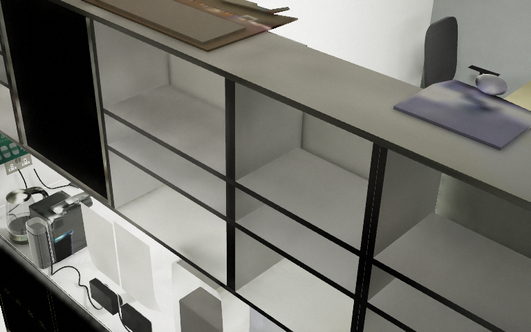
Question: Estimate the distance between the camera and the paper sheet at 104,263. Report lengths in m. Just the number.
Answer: 2.60

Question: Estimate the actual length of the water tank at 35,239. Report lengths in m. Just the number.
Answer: 0.24

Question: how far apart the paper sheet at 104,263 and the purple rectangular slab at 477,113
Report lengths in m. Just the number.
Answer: 1.61

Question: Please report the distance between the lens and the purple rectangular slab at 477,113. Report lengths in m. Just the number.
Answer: 1.50

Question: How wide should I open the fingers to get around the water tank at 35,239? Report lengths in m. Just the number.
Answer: 0.09

